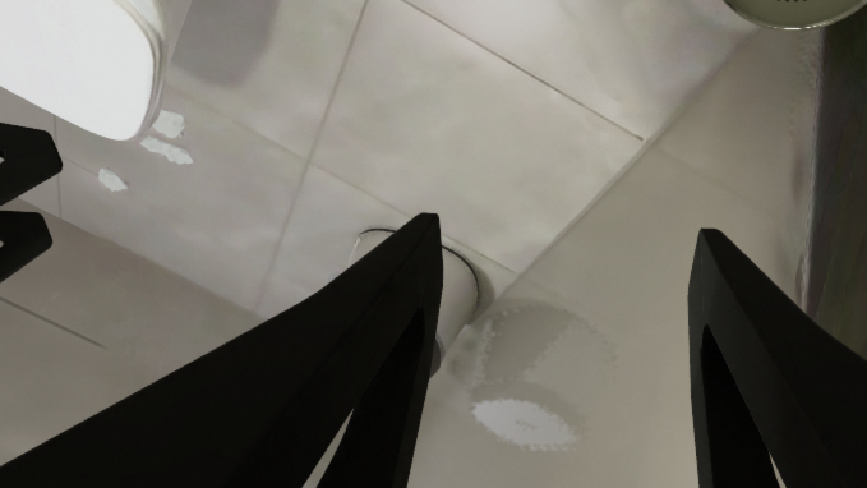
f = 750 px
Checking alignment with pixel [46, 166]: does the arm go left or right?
Left
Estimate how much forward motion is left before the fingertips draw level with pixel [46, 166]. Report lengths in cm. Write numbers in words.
Ten centimetres
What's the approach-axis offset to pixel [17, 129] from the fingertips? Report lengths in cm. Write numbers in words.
Ten centimetres
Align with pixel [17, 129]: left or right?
Left
